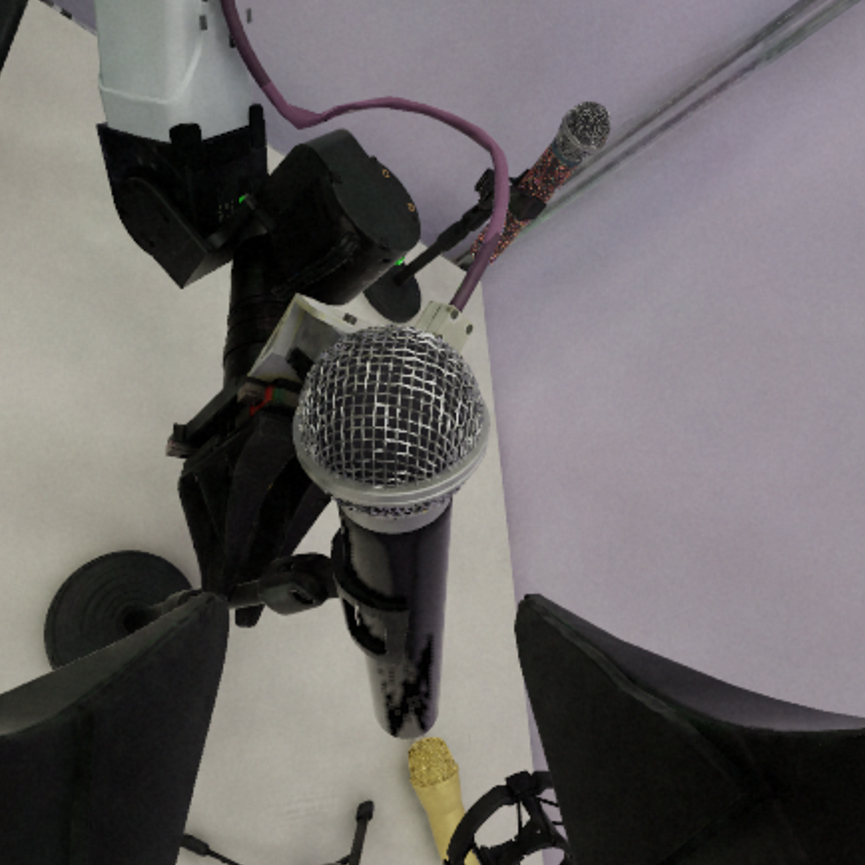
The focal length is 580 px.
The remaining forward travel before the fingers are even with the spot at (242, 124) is 26 centimeters.
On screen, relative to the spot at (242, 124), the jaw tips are lower.
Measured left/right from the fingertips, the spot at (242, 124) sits 7 centimeters left.
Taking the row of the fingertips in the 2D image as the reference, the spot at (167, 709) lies below it.
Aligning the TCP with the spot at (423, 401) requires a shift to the right.
